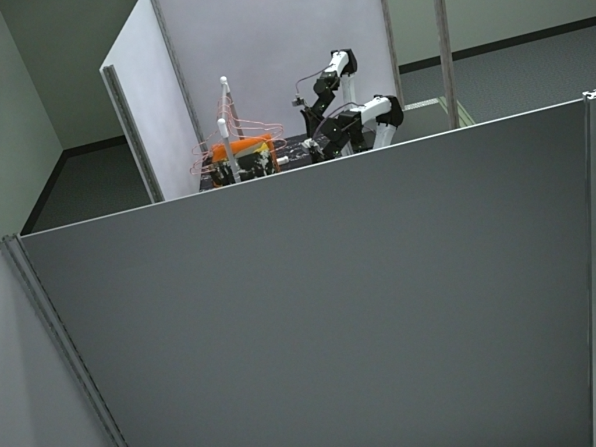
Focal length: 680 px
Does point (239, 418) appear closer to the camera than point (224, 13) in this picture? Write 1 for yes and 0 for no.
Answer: 1
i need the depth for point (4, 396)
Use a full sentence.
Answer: The estimated depth of point (4, 396) from the camera is 1.1 metres.
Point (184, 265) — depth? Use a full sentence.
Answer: Point (184, 265) has a depth from the camera of 1.3 metres.
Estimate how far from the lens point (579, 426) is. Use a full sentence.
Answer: From the viewpoint of this photo, point (579, 426) is 1.6 metres away.
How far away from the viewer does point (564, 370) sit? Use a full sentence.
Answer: Point (564, 370) appears at a camera distance of 1.5 metres.
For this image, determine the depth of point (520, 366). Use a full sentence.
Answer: Seen from the camera, point (520, 366) lies at a depth of 1.5 metres.
